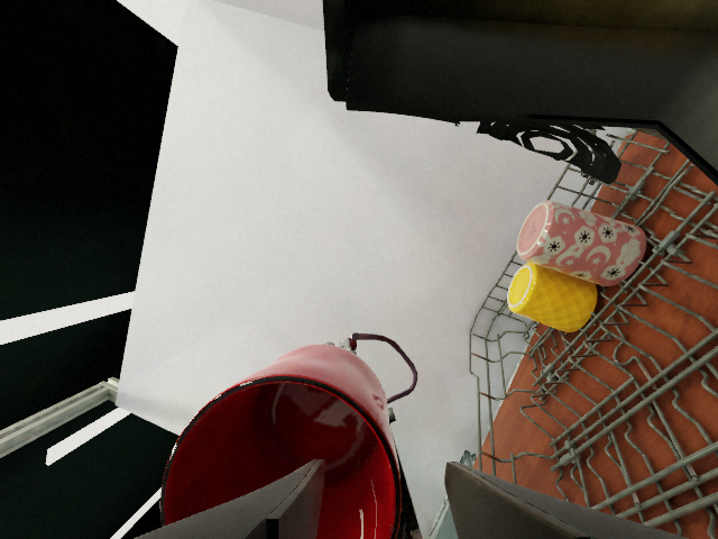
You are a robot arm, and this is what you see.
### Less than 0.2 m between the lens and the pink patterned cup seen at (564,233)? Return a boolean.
False

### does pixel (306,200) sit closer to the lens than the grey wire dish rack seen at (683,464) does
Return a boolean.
False

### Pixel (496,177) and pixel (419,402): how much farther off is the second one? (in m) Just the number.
0.102

